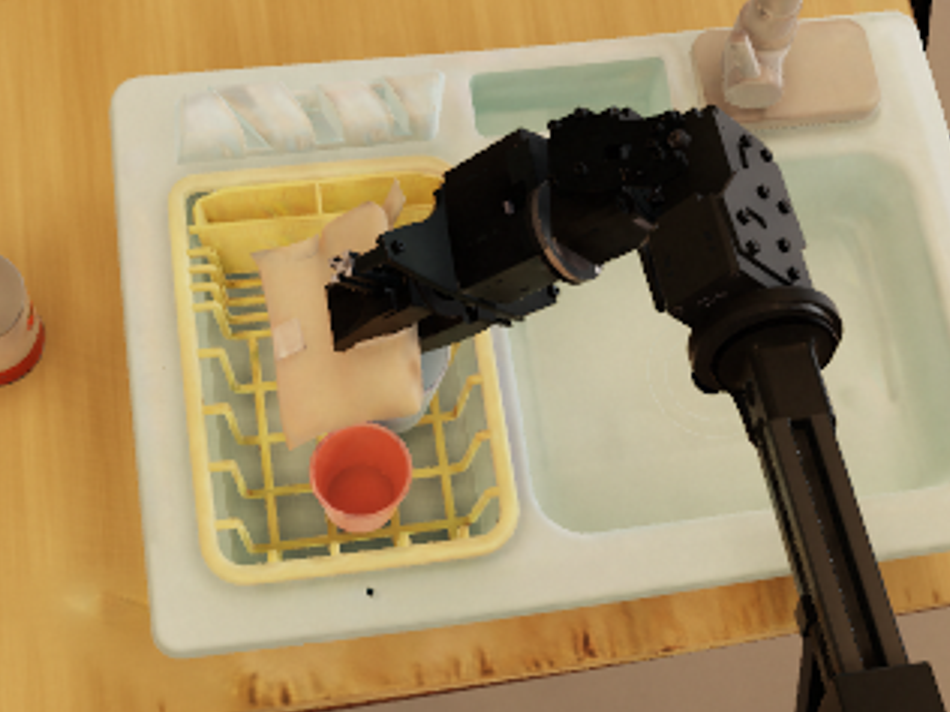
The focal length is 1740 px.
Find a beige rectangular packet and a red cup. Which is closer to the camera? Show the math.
Beige rectangular packet: at (296, 292), depth ≈ 70.3 cm
Red cup: at (365, 473), depth ≈ 78.4 cm
Comparison: 70.3 < 78.4
Closer: beige rectangular packet
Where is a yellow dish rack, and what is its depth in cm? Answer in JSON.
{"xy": [232, 202], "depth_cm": 77.8}
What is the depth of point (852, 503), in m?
0.511
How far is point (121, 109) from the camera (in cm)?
78.6
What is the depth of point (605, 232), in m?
0.614
